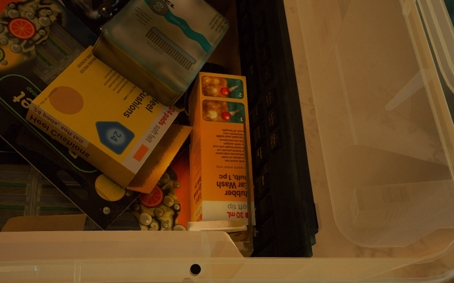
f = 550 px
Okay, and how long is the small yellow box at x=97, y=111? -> 0.108 m.
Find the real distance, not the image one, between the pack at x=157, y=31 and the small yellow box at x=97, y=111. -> 0.085 m.
